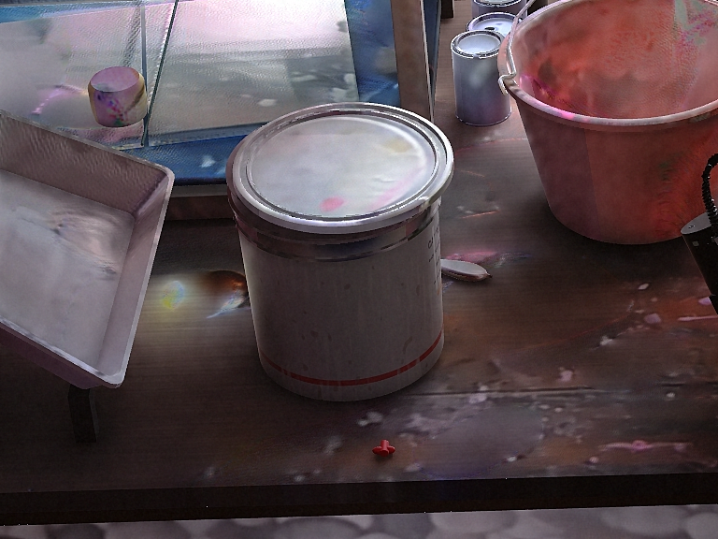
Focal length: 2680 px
Q: Looking at this photo, what's the depth of the grey can @ column 481, row 40? Report lengths in m. Leave out the unit.
A: 2.63
Q: Camera-to-pixel column 56, row 322 range? Report lengths in m. Leave out the unit.
A: 2.29
Q: depth from camera for the white paintbrush @ column 467, row 273
Report lengths in m. Leave out the unit.
A: 2.43
Q: pixel column 410, row 235 further than 3 meters from cam
A: no
Q: Work out how far pixel column 482, row 389 is from the white paintbrush @ column 467, row 273. Report lengths in m. Leave out the unit.
A: 0.16
Q: Is pixel column 482, row 389 less than 4 meters out from the lens?
A: yes
Q: How far is pixel column 56, row 322 from pixel column 471, row 36? Report lengths in m. Leave out the unit.
A: 0.57
